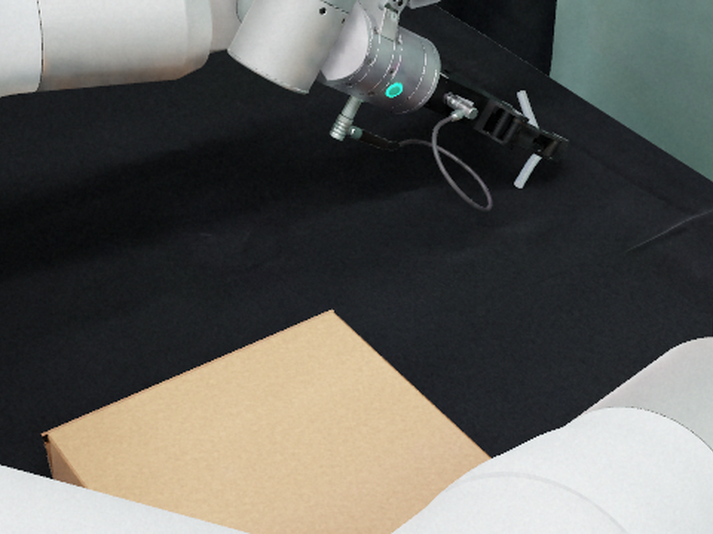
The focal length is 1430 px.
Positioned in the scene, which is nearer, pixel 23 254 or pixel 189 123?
pixel 23 254

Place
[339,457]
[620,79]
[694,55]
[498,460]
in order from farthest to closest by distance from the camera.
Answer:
[620,79] → [694,55] → [339,457] → [498,460]

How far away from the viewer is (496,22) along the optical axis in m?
1.595

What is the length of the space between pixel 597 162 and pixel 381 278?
22.8 centimetres

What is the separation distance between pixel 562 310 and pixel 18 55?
397 mm

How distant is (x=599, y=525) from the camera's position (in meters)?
0.405

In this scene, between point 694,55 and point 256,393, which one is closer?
point 256,393

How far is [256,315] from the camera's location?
0.972 meters

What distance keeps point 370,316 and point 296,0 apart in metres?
0.220

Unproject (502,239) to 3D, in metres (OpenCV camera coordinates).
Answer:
(0.107, -0.020, 1.040)

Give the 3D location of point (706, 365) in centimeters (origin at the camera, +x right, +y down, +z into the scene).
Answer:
(12.9, 3.6, 52.6)

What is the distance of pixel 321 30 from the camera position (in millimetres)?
899

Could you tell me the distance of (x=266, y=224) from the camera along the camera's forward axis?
3.472 feet

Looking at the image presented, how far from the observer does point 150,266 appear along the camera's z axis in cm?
102.0

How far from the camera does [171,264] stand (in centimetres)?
102.1

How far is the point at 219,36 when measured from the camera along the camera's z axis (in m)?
0.942

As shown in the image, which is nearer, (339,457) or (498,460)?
(498,460)

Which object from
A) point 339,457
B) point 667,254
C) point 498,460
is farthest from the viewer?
point 667,254

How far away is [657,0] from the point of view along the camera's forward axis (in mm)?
1511

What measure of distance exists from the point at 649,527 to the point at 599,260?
2.017ft

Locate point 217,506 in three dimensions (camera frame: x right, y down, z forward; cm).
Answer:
(-7.5, 12.9, 77.1)

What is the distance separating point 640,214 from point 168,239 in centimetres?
35.0

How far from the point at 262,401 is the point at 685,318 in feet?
1.010
